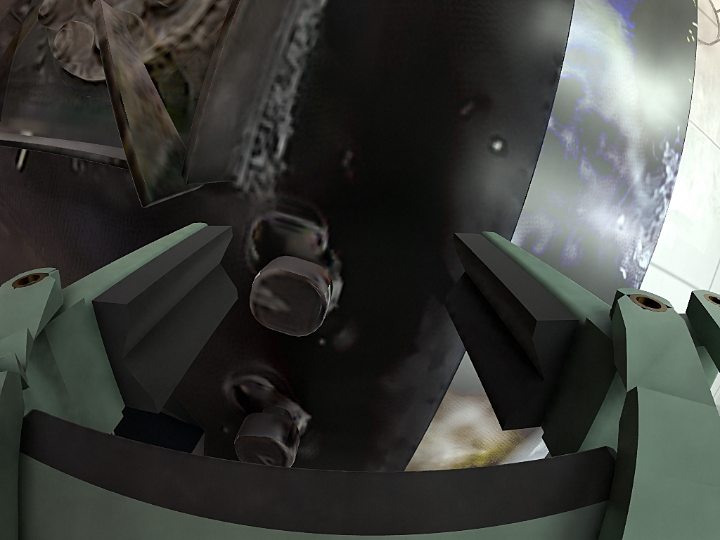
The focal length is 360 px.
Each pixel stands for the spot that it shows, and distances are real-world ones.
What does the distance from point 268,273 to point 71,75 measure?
0.187 meters

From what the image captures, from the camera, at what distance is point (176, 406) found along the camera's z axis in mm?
210

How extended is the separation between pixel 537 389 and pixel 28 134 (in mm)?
308

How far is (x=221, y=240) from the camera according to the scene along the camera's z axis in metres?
0.084

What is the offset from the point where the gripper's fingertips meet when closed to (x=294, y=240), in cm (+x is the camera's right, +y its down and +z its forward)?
(-2.8, -1.2, 7.5)

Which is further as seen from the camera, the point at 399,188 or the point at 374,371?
the point at 374,371

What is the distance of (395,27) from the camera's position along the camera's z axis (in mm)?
145

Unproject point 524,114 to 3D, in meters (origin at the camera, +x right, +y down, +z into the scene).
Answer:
(0.082, -0.077, 0.153)

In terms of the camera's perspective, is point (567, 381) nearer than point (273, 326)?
Yes

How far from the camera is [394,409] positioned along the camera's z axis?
0.200 metres

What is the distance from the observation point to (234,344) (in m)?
0.194

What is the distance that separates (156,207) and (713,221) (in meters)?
1.813

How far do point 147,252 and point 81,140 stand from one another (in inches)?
7.03

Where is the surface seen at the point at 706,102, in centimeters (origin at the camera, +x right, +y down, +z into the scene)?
(142.0, -68.6, 85.0)

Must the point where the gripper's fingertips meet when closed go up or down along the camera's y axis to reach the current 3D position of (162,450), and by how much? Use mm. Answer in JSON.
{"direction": "down", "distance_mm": 16}

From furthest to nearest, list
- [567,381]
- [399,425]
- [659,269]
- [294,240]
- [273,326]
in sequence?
[659,269], [399,425], [294,240], [273,326], [567,381]

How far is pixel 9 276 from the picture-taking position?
19.3 centimetres

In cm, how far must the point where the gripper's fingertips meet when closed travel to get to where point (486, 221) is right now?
9.9

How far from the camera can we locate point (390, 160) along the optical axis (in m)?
0.163

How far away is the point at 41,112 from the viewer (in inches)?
6.24

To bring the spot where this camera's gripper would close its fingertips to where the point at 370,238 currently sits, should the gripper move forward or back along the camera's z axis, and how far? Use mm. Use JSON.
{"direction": "forward", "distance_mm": 73}

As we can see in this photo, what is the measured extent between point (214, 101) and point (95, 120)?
0.114m

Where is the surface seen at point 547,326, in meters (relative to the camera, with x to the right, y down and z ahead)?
(0.027, 0.008, 0.046)

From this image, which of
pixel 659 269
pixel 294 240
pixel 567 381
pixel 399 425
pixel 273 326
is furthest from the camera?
pixel 659 269

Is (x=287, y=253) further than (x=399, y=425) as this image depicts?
No

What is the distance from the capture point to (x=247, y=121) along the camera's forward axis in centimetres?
15.8

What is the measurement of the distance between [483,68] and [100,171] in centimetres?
21.9
